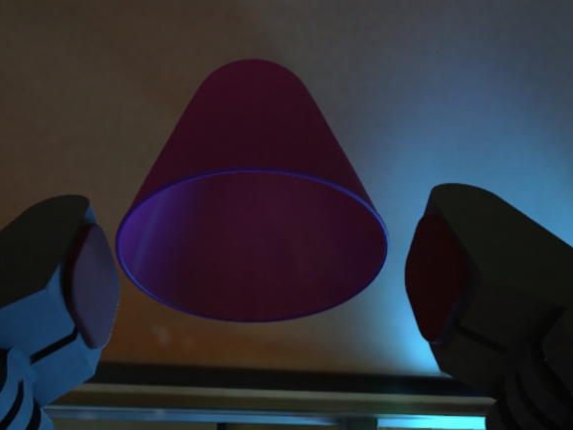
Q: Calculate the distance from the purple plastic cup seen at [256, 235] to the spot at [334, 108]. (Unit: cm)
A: 7.0 cm
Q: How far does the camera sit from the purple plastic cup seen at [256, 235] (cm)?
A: 14.4 cm
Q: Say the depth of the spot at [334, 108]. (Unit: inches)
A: 6.0 in
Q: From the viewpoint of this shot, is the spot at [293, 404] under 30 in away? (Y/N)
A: Y
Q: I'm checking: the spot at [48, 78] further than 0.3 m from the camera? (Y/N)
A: N
